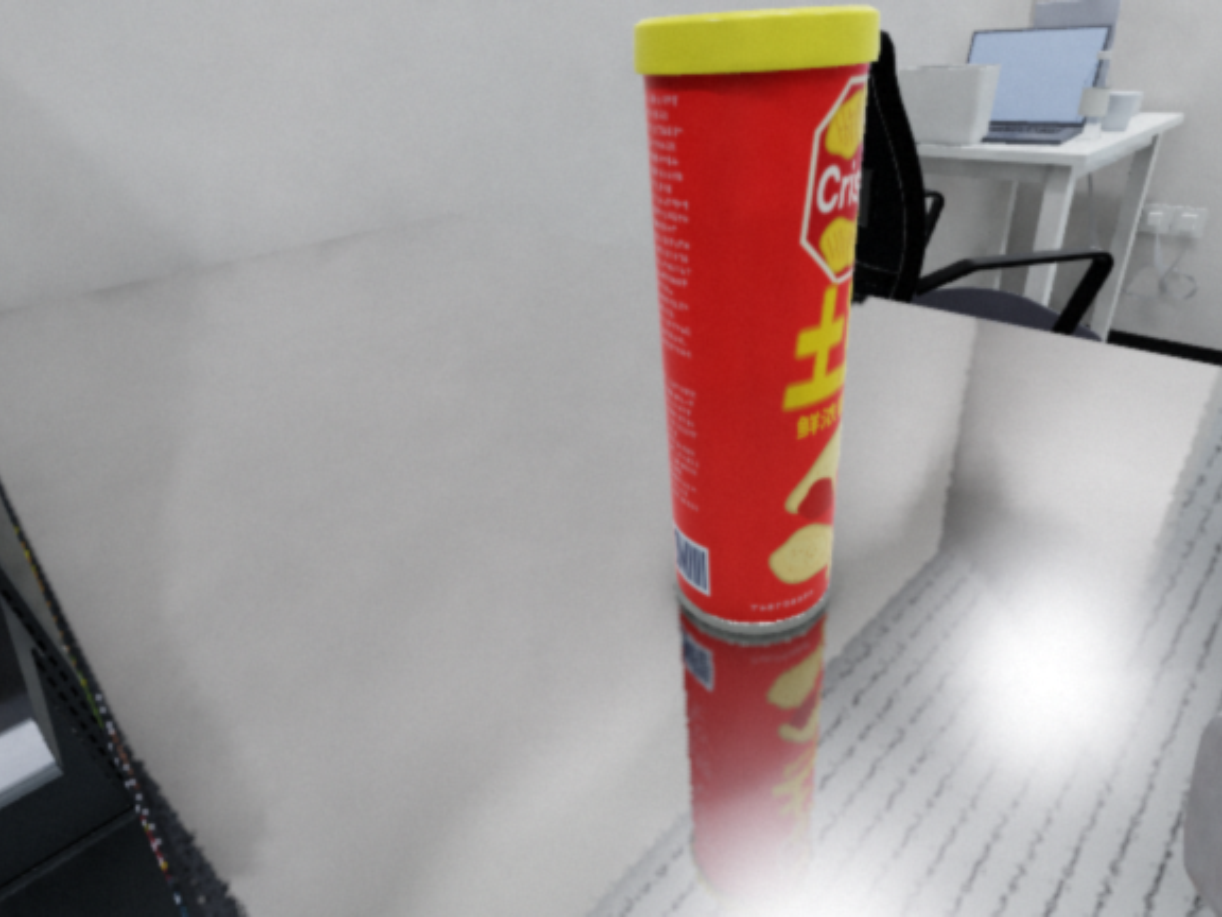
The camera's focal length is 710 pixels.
In reality, the red chip can near (781, 298) is 0.2 feet wide.
The actual distance between the desk near (1076, 162) and the red chip can near (781, 298) is close to 5.7 feet.
